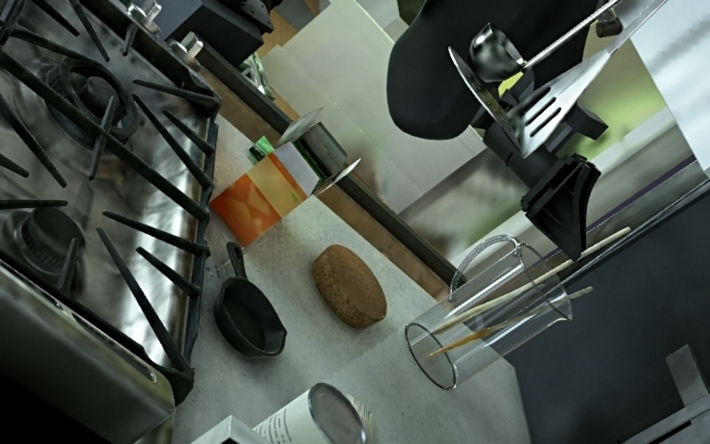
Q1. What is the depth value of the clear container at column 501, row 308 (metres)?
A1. 1.36

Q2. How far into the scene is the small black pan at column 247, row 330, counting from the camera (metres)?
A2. 1.13

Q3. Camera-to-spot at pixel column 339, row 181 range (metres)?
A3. 1.76

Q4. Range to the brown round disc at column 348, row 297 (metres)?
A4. 1.30

